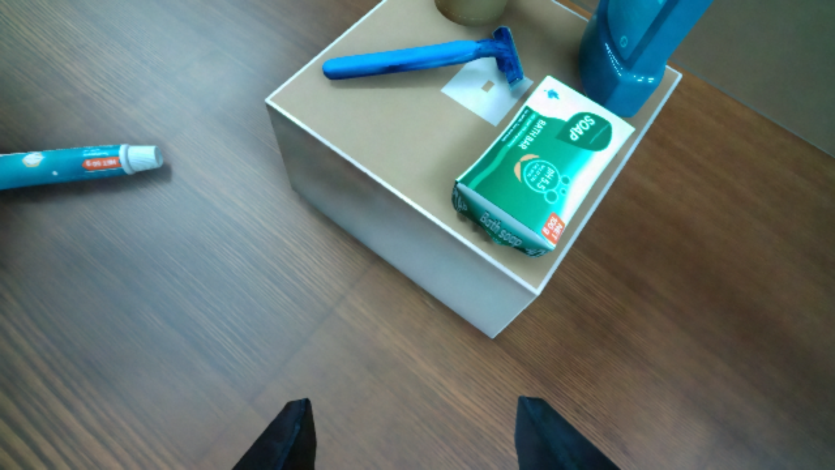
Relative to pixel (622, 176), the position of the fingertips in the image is lower.
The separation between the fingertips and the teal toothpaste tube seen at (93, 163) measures 331 mm.
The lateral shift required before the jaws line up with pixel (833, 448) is 283 mm right.
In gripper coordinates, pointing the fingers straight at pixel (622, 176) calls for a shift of 180 mm right and 39 mm down.
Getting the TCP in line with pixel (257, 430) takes 93 mm left and 150 mm down.
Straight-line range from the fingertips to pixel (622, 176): 346 mm.
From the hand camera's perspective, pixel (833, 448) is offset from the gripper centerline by 183 mm down.
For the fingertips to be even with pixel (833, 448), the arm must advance 144 mm.
